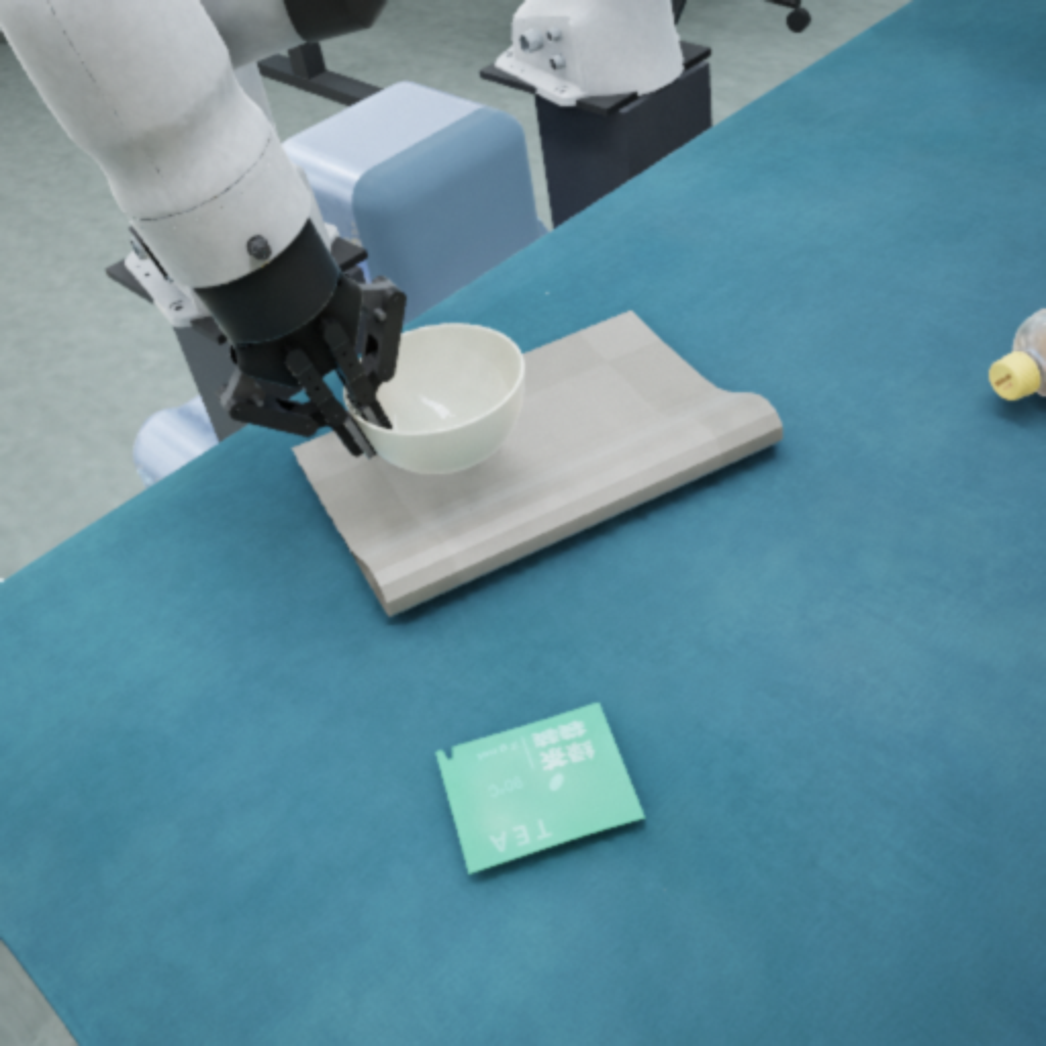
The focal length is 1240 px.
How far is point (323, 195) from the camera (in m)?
1.262
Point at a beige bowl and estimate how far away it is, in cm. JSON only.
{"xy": [440, 393], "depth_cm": 85.0}
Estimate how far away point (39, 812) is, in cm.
73.6
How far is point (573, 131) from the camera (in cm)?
138.7
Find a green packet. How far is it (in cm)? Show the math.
Position in the image: (524, 789)
Edge pixels: (452, 813), (620, 759)
Apparent size = √((620 − 452)² + (813 − 759)²) = 176 px
True size ≈ 9.9 cm
Depth = focal length × true size / apparent size = 1240 × 9.9 / 176 = 69.8 cm
